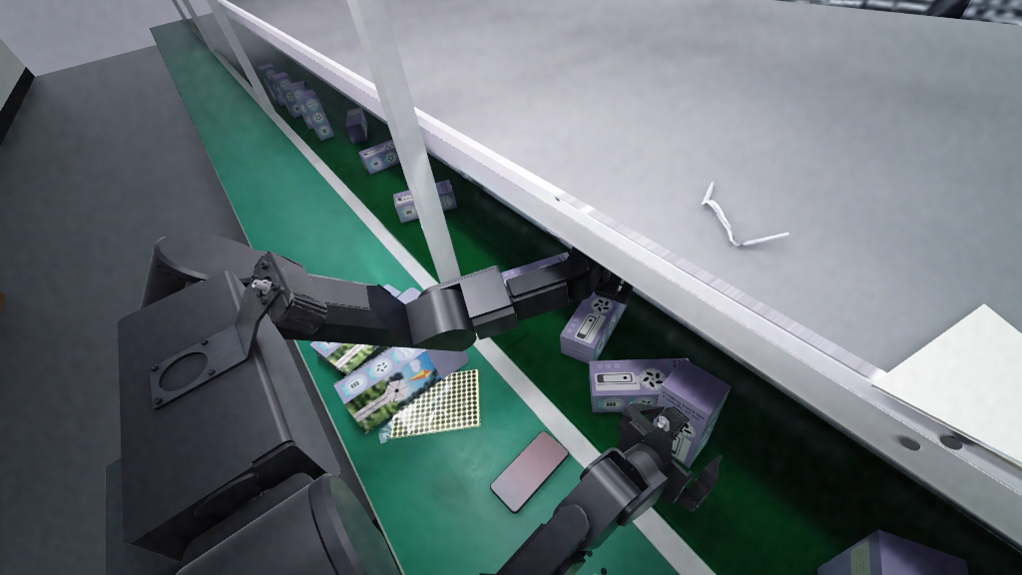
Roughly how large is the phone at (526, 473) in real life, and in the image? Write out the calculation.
True span ≈ 14.7 cm
Opposite edges: (501, 502), (556, 440)
Span in pixels = √((556 - 501)² + (502 - 440)²) = 83 px
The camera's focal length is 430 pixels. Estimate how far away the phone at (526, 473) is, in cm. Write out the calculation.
Depth = focal length × true span / span in pixels = 430 × 14.7 / 83 = 76.2 cm
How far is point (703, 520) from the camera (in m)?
0.70
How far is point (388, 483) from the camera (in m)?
0.80
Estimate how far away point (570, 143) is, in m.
0.58
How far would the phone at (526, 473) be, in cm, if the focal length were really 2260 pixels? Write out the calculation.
Depth = focal length × true span / span in pixels = 2260 × 14.7 / 83 = 400.3 cm
